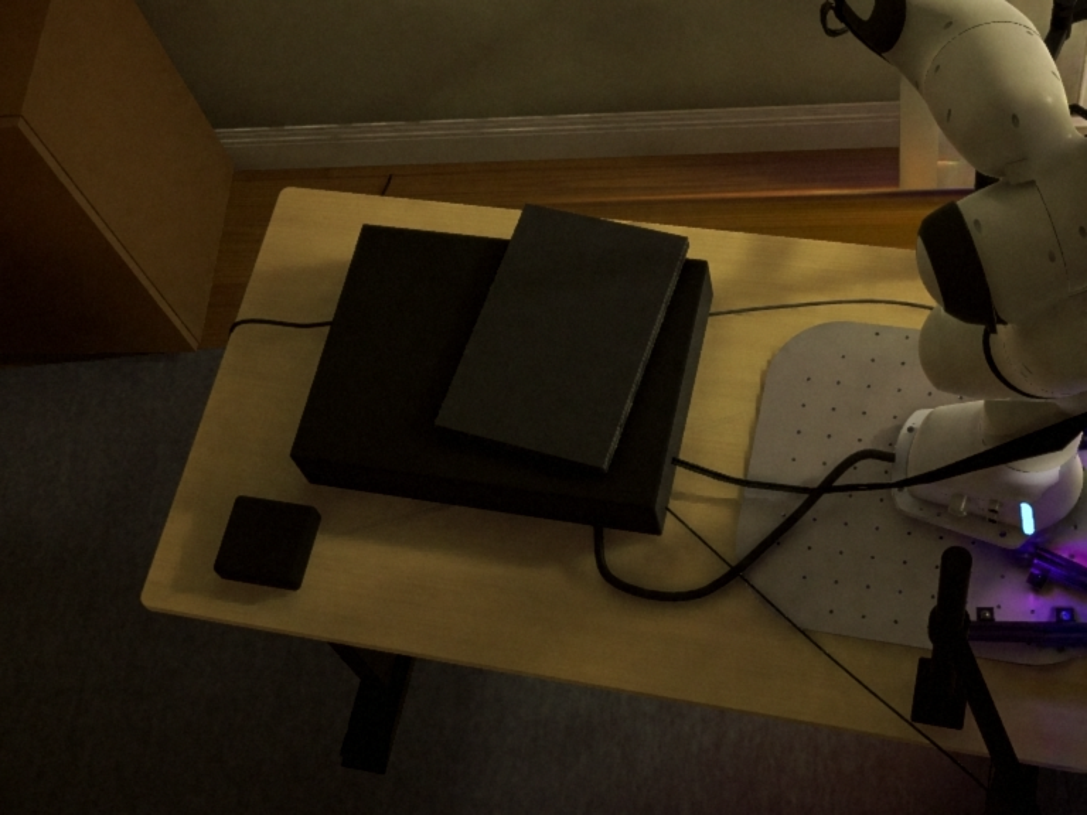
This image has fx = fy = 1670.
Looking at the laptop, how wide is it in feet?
Roughly 0.8 ft.
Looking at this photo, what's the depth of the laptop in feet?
The camera is 6.9 ft from the laptop.
